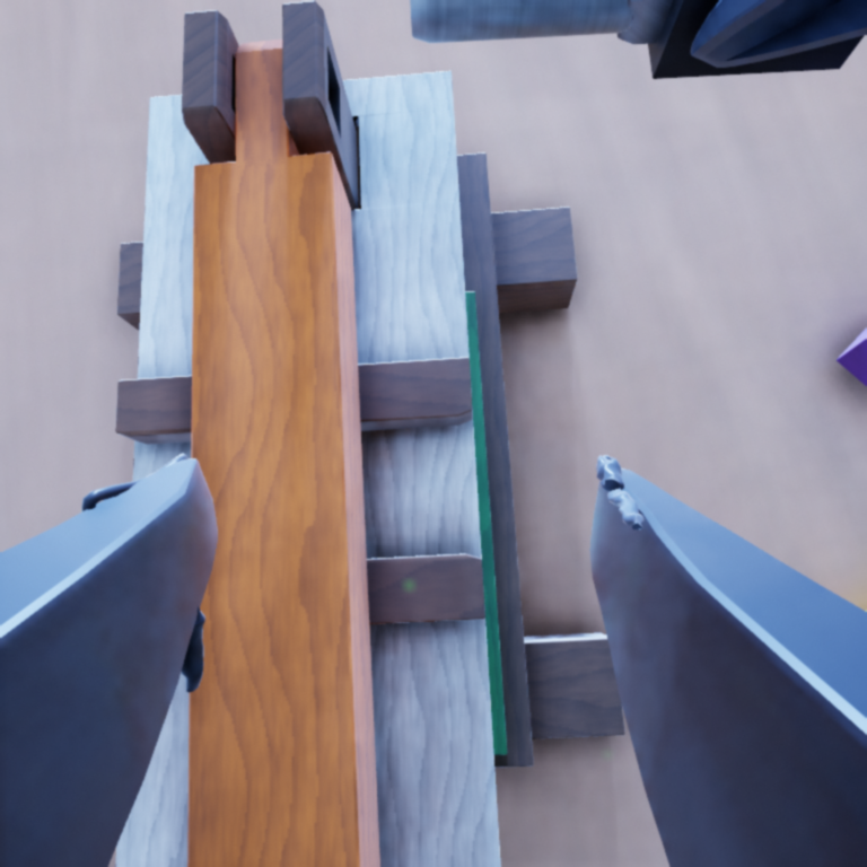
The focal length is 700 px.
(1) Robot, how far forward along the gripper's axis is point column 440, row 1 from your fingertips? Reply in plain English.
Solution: 69 millimeters from the fingertips.
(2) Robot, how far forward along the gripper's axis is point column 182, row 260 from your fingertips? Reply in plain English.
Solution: 90 millimeters from the fingertips.
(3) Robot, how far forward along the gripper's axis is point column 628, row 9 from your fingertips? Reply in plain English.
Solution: 70 millimeters from the fingertips.
